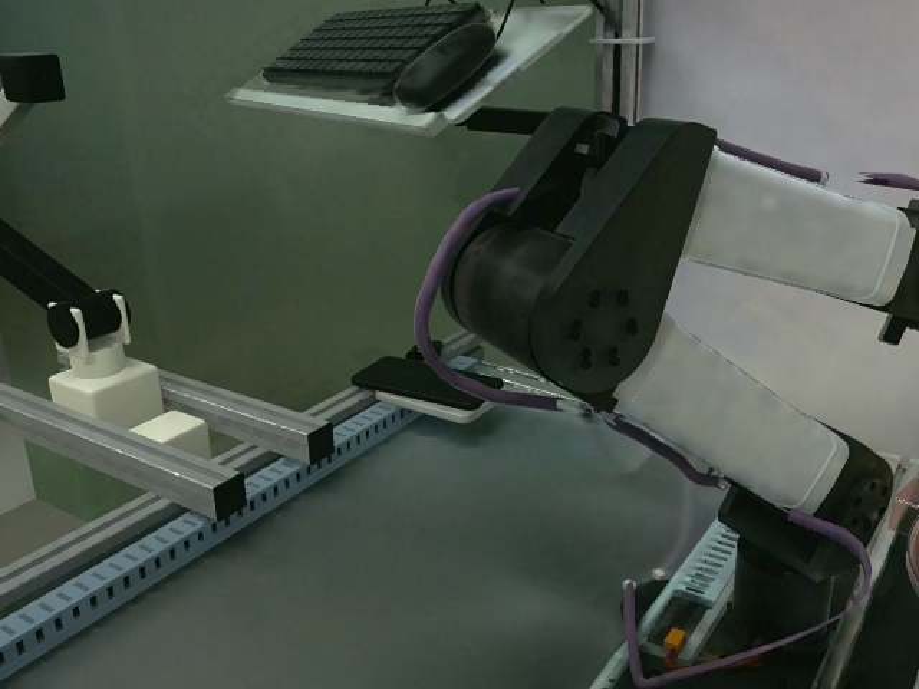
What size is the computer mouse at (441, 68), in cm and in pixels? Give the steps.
Actual size ≈ 10.3 cm
Edges: (399, 104), (491, 27)
Size in pixels = √((491 - 399)² + (104 - 27)²) = 120 px
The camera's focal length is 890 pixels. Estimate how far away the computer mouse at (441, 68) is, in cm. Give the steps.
Depth = focal length × actual size / size in pixels = 890 × 10.3 / 120 = 76.4 cm
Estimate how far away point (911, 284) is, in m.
0.502
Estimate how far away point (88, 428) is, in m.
0.803
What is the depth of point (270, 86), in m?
1.071
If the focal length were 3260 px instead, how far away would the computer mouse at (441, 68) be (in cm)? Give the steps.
Depth = focal length × actual size / size in pixels = 3260 × 10.3 / 120 = 279.8 cm
